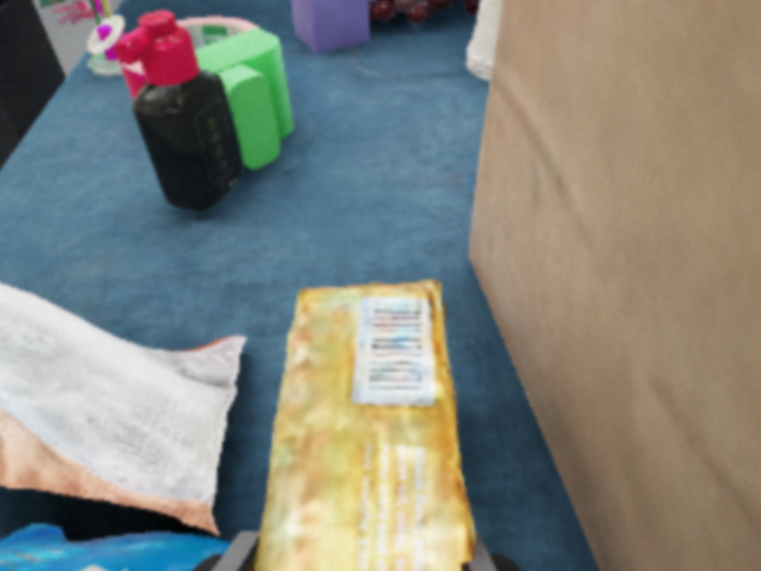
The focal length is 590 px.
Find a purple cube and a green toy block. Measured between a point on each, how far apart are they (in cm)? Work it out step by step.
Purple cube: pixel (345, 23), depth ≈ 49.7 cm
Green toy block: pixel (268, 108), depth ≈ 35.9 cm
Offset in the image plane ≈ 11.5 cm
Depth offset = 49.7 − 35.9 = 13.8 cm
Total distance = √(offset in the image plane² + depth offset²) = √(11.5² + 13.8²) = 18.0 cm
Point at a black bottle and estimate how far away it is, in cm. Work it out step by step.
Location: (188, 118)
Edges: (175, 85), (206, 211)
Size in pixels = √((206 − 175)² + (211 − 85)²) = 130 px
Real size ≈ 7.3 cm
Depth = focal length × real size ÷ size in pixels = 590 × 7.3 ÷ 130 = 33.1 cm
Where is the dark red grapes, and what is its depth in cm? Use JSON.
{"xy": [415, 11], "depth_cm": 51.6}
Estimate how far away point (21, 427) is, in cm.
20.3
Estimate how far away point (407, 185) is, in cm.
35.7
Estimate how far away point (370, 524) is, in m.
0.126
